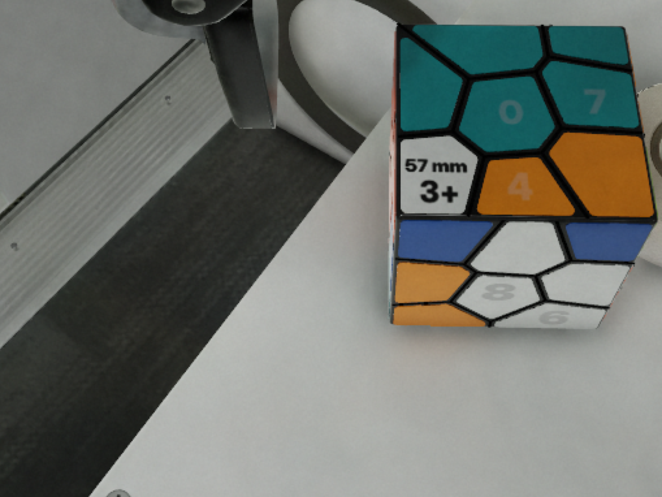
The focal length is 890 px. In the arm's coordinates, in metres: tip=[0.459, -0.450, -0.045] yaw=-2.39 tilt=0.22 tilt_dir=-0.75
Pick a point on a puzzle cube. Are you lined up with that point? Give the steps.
Puzzle cube: pixel (477, 238)
Going straight down, the gripper lands at: (489, 204)
Gap right in the picture ≈ -0.002 m
Gap up in the picture ≈ -0.004 m
Picture right, in the arm's axes = (cos(yaw), sin(yaw)) = (cos(-2.39), sin(-2.39)) = (-0.731, -0.683)
Picture up, in the arm's axes = (-sin(yaw), cos(yaw)) = (0.683, -0.731)
Move = gap right · picture right + gap up · picture up = -0.002 · (-0.731, -0.683) + (-0.004) · (0.683, -0.731) = (-0.001, 0.004) m
Target = tip + move = (0.459, -0.450) + (-0.001, 0.004) = (0.458, -0.446) m
Distance to move = √((-0.001)² + 0.004²) = 0.004 m
Lined up (within 0.02 m)? 0.004 < 0.02, so yes
